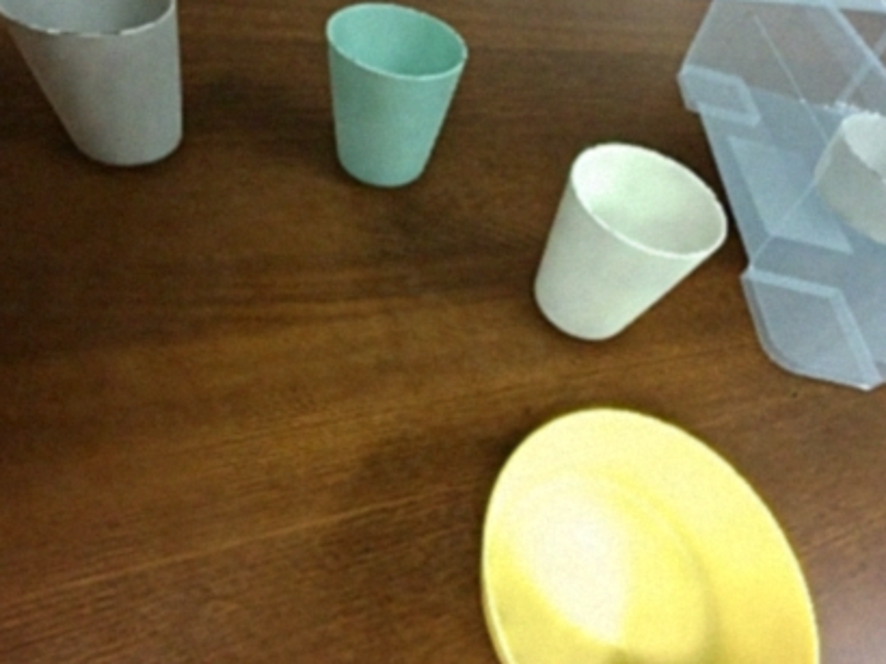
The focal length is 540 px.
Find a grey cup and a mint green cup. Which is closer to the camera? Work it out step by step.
Grey cup: pixel (94, 37), depth ≈ 24.0 cm
Mint green cup: pixel (370, 87), depth ≈ 27.7 cm
Compare the depths: 24.0 < 27.7
Answer: grey cup
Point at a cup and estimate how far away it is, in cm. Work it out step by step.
Pixel: (653, 234)
Endpoints: (537, 300), (685, 168)
Size in pixels = √((685 - 537)² + (300 - 168)²) = 198 px
Physical size ≈ 10.1 cm
Depth = focal length · physical size / size in pixels = 540 · 10.1 / 198 = 27.5 cm
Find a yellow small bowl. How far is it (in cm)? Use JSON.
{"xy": [623, 569], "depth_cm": 22.6}
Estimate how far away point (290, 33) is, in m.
0.433
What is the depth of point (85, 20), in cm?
29.4
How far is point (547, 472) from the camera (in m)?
0.237
